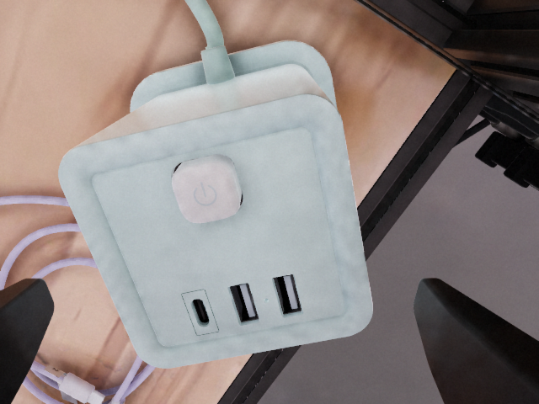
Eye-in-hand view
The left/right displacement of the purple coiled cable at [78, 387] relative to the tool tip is 9.2 centimeters to the left.
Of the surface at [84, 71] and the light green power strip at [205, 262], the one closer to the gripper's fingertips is the light green power strip at [205, 262].
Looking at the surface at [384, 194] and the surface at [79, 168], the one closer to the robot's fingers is the surface at [79, 168].
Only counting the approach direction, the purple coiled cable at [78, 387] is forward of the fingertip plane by 5.7 centimeters.
